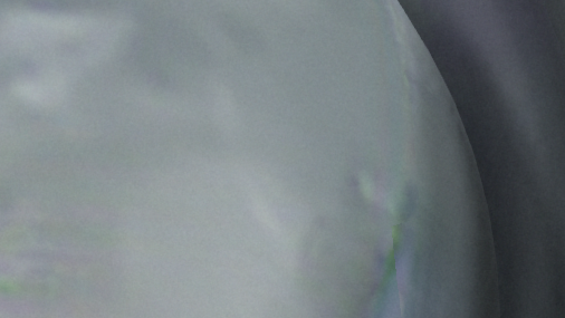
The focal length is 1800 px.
> What's the depth to point (554,179)?
0.381 m.
> What depth would a depth sensor at the camera report for point (210,42)?
0.328 m.
> Say the depth of point (322,248).
0.317 m.
> Report the depth difference of point (549,233) with respect to point (206,177).
0.060 m.
> Using depth, how far is point (395,37) from point (554,179)?
0.054 m.
> Distance between point (379,99) and point (210,42) please
0.033 m.
> Point (379,99) is how far from the camera?
0.336 m.
> Straight-line distance, point (322,248) to point (549,233)?
0.079 m.
